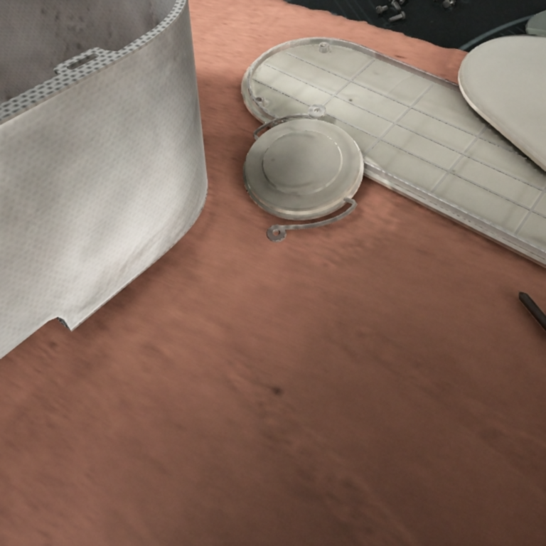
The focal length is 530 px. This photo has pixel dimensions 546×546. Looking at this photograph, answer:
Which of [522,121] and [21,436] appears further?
[522,121]

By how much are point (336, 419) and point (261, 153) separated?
0.085 m

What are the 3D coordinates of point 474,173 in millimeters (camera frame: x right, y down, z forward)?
(63, -31, 163)

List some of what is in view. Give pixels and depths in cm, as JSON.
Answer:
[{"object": "dark grey pointed rod", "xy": [526, 302], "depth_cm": 13.7}]

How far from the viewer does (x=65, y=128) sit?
0.320 feet

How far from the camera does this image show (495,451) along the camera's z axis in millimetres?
119

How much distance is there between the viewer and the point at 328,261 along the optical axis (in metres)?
0.150

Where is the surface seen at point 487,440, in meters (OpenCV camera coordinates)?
(0.049, 0.038, 0.120)

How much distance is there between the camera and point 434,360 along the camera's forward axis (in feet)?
0.432

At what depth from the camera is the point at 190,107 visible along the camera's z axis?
0.426ft

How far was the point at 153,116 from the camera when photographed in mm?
116

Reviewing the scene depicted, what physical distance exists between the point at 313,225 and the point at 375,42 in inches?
4.03

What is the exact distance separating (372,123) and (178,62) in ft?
0.270

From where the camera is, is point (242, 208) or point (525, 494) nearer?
point (525, 494)

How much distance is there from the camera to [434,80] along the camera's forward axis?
7.46 inches

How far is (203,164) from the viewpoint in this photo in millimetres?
152

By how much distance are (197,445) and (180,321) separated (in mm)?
33
